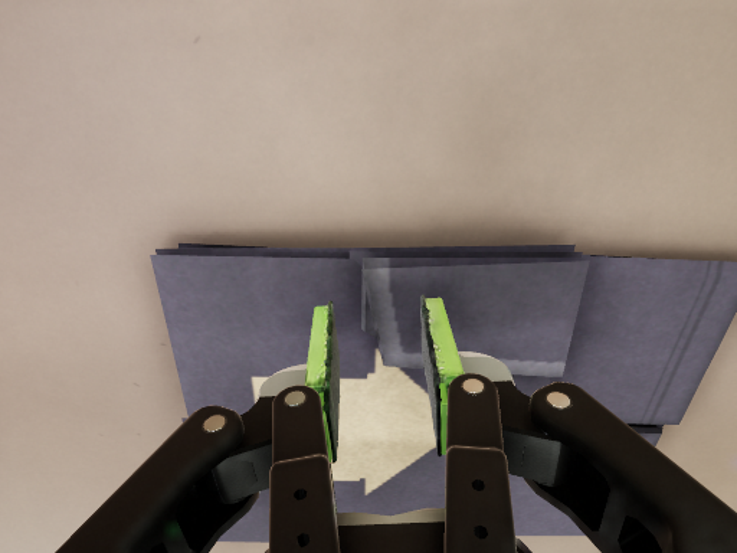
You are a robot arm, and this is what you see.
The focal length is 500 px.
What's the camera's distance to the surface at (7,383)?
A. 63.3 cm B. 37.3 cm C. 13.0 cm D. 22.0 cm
D
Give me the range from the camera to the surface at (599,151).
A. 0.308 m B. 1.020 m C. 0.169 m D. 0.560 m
C
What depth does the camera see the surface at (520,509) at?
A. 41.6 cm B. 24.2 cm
B
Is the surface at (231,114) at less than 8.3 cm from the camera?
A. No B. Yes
A
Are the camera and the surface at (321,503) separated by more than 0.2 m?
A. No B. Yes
A
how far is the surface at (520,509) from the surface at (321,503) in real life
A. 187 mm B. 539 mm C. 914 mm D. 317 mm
A
